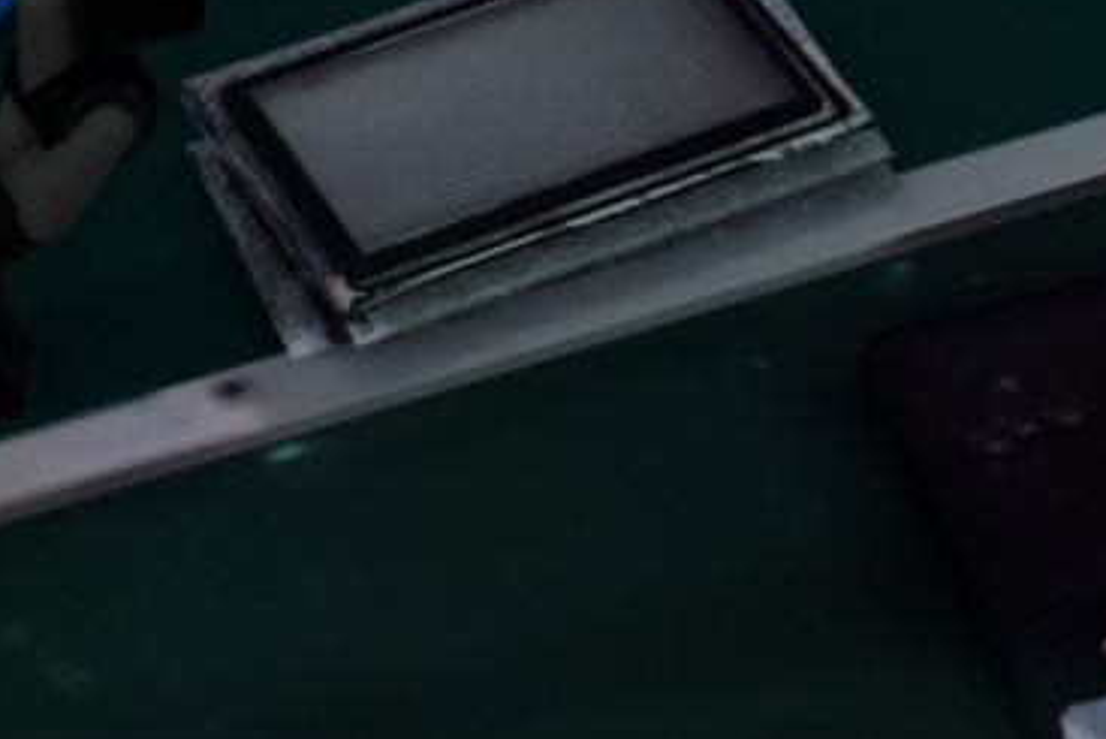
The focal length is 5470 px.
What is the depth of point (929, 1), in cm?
272.2
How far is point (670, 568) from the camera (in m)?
2.41
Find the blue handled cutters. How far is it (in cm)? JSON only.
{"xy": [4, 4], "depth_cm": 272.7}
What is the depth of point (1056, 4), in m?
2.72
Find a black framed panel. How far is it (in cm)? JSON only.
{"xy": [348, 128], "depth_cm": 256.8}
